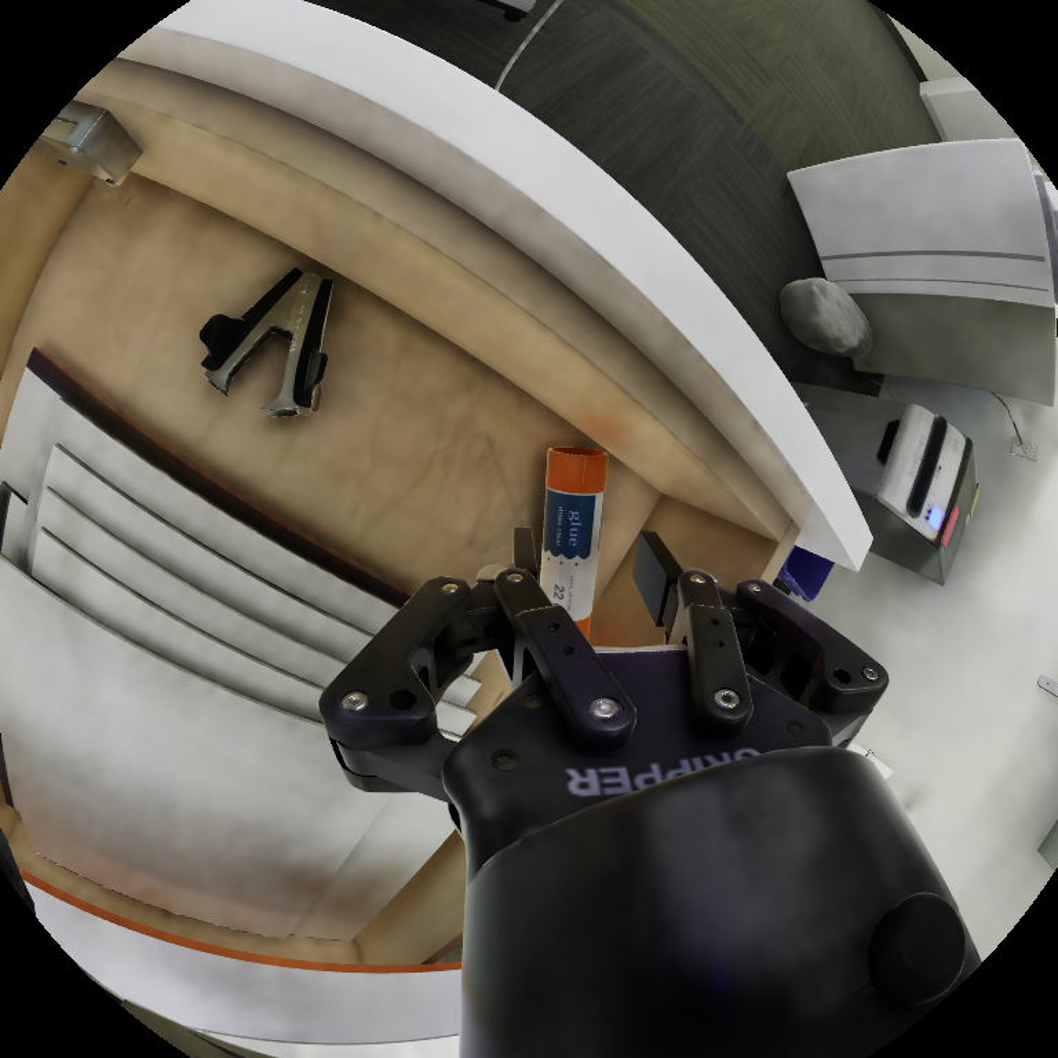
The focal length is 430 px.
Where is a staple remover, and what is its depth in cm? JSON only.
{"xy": [298, 289], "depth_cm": 12.5}
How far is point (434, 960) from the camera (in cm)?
19.0
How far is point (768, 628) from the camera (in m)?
0.120
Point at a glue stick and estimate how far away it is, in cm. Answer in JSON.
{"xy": [579, 561], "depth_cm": 19.1}
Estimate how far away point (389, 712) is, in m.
0.074
